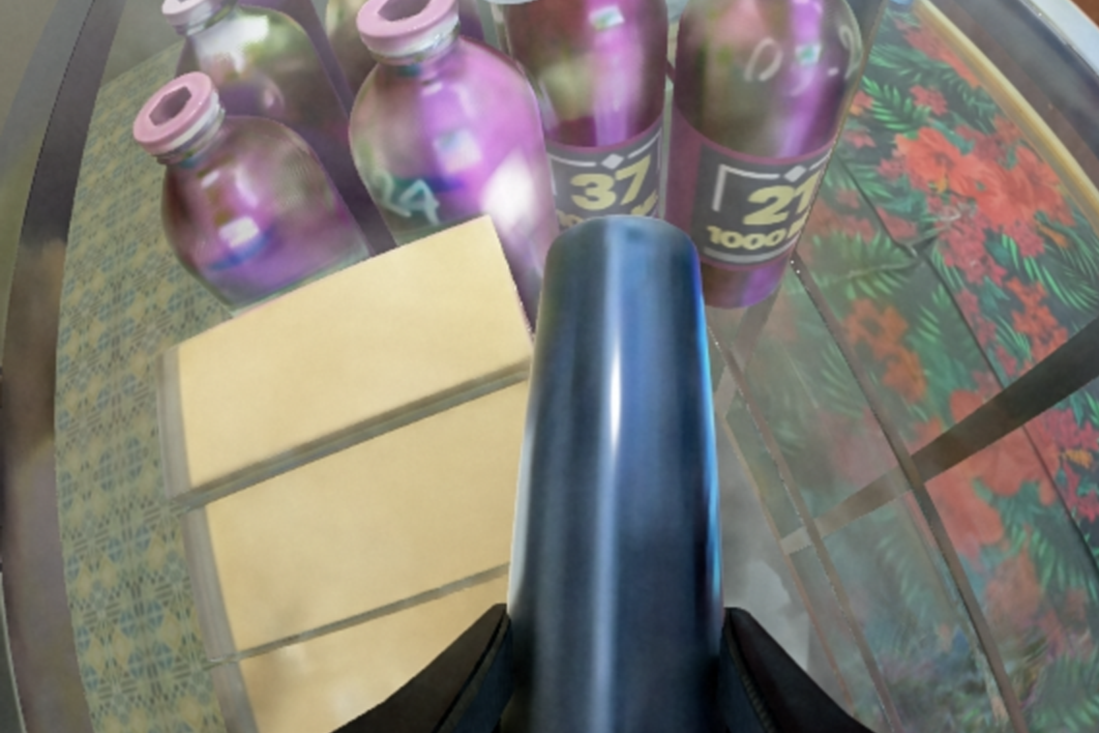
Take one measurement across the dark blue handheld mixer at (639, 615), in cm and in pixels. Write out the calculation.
Actual size ~ 3.0 cm
Edge pixels: (509, 615), (723, 615)
Size in the image = 723 - 509 = 214 px
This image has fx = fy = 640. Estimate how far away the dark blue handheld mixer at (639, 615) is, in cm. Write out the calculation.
Depth = focal length * actual size / size in the image = 640 * 3.0 / 214 = 9.0 cm
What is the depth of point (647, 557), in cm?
8.2
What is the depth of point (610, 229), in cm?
10.4
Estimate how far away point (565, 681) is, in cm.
7.6
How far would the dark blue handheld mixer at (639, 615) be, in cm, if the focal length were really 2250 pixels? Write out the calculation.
Depth = focal length * actual size / size in the image = 2250 * 3.0 / 214 = 31.5 cm
